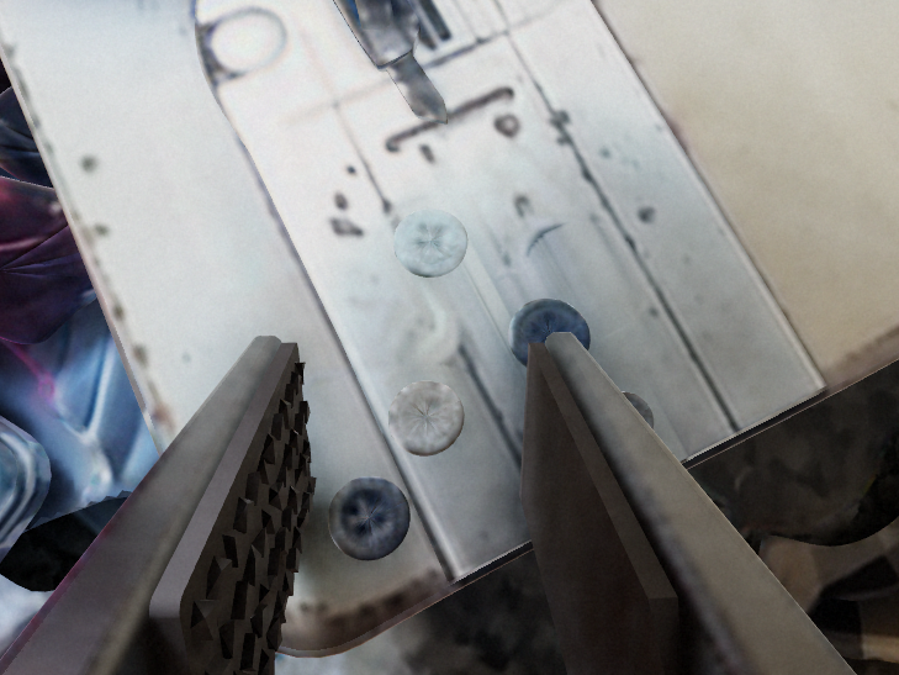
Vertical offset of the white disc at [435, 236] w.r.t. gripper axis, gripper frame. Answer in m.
Up by 0.022 m.
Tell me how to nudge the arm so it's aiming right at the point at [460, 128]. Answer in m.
Right by 0.008 m, up by 0.037 m.
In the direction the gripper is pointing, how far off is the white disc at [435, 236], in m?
~0.022 m.
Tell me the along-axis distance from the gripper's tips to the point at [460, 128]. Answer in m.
~0.035 m.
